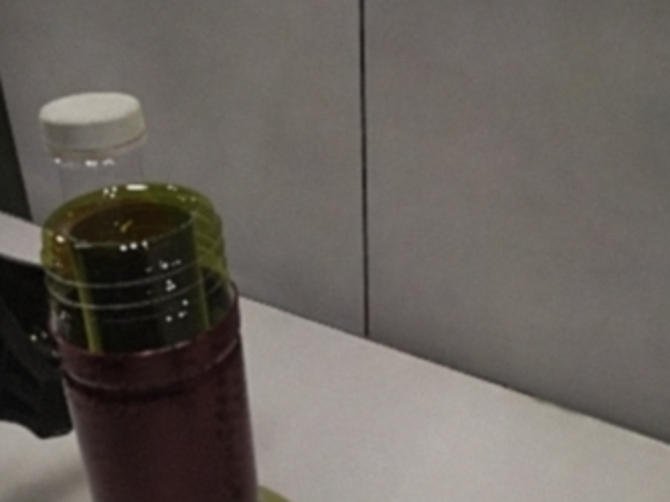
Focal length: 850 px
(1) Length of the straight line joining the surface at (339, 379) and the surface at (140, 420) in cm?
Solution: 36.5
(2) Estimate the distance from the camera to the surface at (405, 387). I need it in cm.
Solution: 48.5
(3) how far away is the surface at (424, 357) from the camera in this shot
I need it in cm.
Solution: 50.9
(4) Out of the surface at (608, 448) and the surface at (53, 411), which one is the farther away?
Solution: surface at (608, 448)
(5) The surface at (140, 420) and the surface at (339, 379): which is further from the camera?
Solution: surface at (339, 379)
